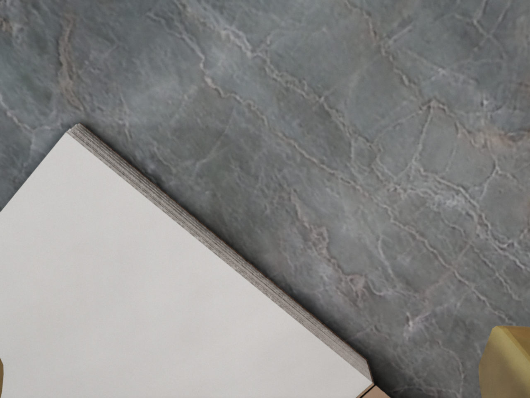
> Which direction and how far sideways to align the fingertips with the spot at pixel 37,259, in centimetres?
7.4 centimetres to the left, approximately.
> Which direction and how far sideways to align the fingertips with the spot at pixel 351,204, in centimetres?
3.4 centimetres to the right, approximately.
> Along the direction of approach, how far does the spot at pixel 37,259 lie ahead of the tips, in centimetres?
8.1 centimetres from the fingertips.
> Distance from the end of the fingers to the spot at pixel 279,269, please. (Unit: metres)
Around 0.120 metres, I'd say.
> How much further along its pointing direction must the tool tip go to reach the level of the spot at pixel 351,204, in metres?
0.100 metres along the approach axis.
